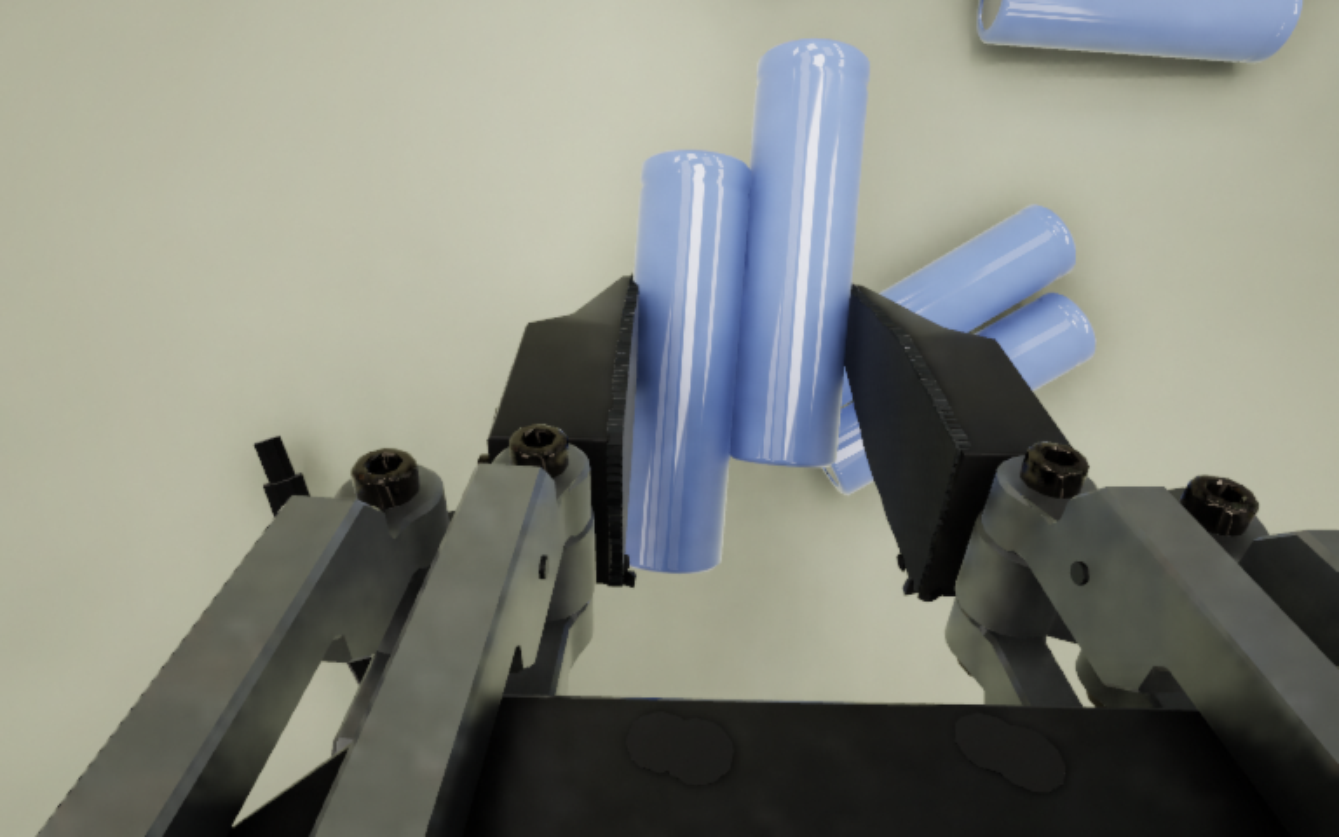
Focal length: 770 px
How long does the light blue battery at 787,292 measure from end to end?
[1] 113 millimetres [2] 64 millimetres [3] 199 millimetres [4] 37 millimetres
2

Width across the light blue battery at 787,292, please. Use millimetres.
17 millimetres

